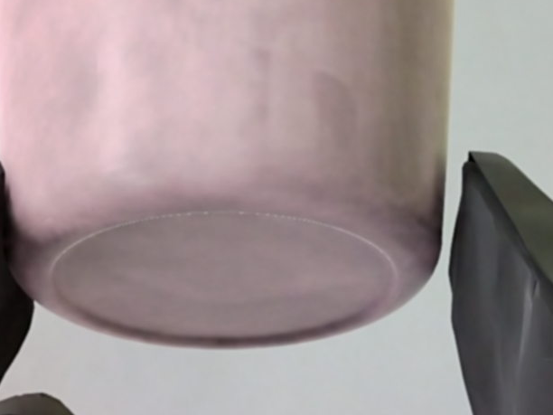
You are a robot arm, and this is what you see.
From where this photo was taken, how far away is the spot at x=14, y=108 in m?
about 0.152 m
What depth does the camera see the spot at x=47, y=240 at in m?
about 0.145 m
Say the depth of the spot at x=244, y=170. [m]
about 0.135 m
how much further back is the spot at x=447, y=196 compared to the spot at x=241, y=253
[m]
about 0.478 m
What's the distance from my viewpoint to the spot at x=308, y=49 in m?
about 0.141 m
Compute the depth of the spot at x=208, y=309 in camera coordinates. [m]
about 0.169 m
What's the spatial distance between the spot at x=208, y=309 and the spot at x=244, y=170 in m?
about 0.039 m
